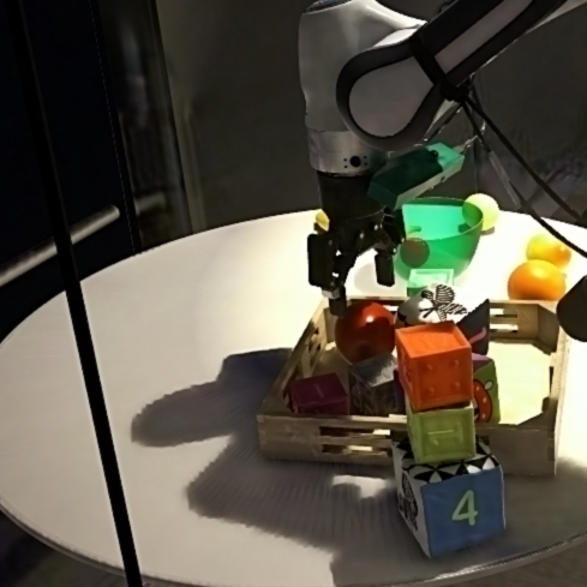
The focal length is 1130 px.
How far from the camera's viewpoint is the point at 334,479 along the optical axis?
1.139 metres

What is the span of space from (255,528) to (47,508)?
0.221m

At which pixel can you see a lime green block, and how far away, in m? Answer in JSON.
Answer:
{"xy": [454, 435], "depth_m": 0.992}

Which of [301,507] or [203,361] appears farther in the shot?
[203,361]

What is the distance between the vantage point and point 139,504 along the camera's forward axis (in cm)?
113.7

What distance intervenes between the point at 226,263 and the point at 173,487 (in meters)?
0.557

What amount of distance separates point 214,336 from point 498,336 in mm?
361

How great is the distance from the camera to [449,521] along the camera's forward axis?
3.269ft

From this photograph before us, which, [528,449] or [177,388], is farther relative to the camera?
[177,388]

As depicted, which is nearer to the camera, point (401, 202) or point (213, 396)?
point (401, 202)

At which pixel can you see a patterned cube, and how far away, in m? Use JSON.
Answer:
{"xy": [449, 516], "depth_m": 0.995}

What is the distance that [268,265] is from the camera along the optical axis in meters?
1.635

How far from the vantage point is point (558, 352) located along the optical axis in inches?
47.79

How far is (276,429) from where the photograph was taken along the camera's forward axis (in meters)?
1.167

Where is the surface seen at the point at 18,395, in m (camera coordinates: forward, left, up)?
(1.366, 0.328, -0.122)

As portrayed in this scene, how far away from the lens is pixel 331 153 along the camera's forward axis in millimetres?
1191

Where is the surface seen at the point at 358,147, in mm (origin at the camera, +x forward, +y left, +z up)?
(1185, -68, 154)

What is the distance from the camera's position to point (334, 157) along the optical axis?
119.3 cm

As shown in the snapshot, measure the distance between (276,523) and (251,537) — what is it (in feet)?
0.095
